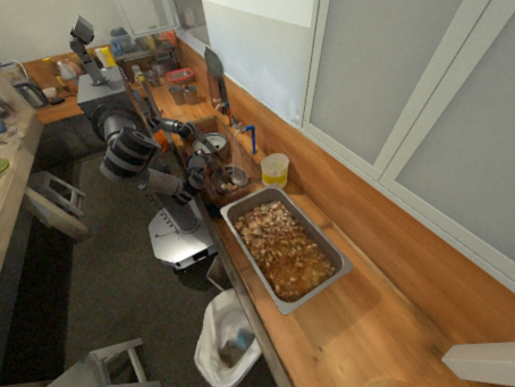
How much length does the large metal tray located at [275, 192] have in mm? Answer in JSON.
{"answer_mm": 530}
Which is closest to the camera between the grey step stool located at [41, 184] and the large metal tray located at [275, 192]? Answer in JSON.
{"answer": "large metal tray"}
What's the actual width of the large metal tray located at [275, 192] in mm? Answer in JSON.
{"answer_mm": 324}
